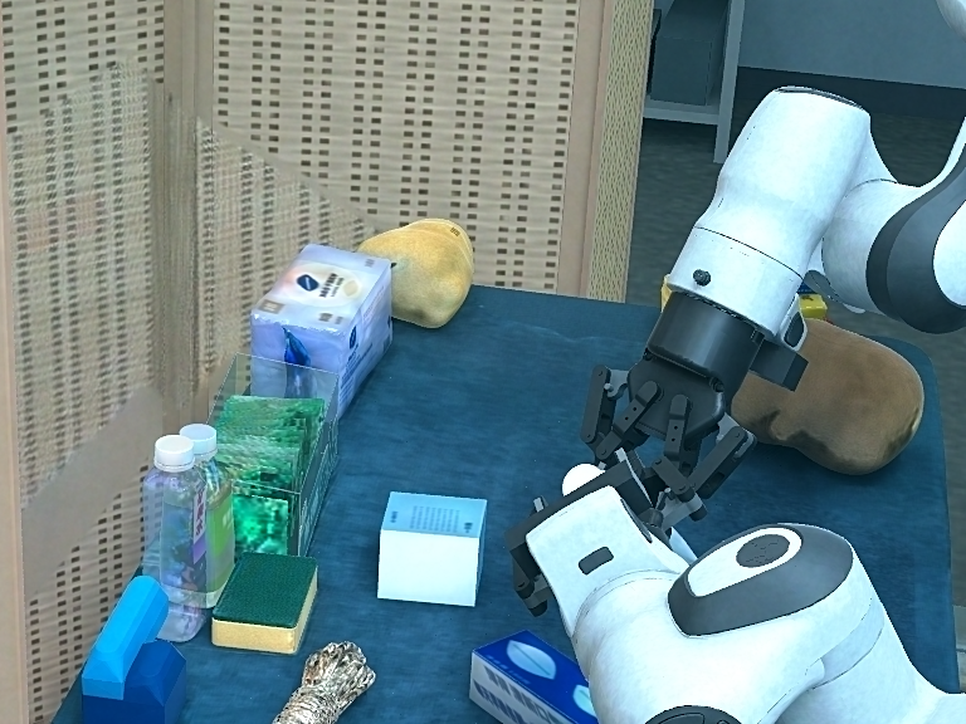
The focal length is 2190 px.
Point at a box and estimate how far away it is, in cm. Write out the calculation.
Location: (424, 570)
Edge pixels: (426, 601), (436, 495)
Size in pixels = sqrt((436 - 426)**2 + (601 - 495)**2) = 106 px
Actual size ~ 9.5 cm
Distance from the camera = focal length * actual size / size in pixels = 2190 * 9.5 / 106 = 196.3 cm
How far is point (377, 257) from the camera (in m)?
2.362
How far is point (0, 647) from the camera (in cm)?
97.2
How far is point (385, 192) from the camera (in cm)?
264.5
